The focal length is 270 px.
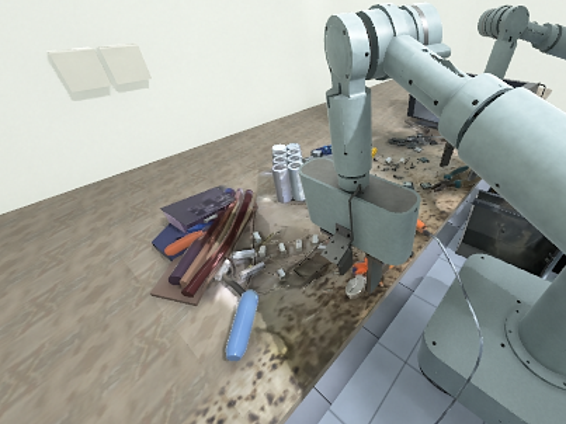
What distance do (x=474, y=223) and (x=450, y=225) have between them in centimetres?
24.3

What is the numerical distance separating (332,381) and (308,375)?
81.7 centimetres

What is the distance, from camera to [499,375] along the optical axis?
60.4 centimetres

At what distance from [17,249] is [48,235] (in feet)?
0.157

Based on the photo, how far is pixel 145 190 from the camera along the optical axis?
2.651 feet

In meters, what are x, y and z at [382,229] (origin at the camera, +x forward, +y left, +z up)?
(0.268, -0.110, -0.018)

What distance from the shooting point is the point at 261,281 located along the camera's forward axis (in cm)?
49.3

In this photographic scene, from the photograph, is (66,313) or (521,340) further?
(521,340)

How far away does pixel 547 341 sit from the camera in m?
0.550

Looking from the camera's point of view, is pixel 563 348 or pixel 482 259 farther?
pixel 482 259

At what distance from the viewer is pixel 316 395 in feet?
3.288

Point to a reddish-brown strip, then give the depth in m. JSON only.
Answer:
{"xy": [173, 285], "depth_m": 0.515}

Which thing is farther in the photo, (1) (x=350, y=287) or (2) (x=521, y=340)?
(2) (x=521, y=340)

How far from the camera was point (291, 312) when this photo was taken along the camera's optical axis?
0.432m

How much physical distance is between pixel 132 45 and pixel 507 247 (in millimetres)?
1721

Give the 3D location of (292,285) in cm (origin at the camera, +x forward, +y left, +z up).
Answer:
(47.1, -2.9, -12.5)

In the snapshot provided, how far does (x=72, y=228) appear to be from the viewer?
0.716 meters

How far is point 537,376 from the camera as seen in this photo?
57.5 centimetres
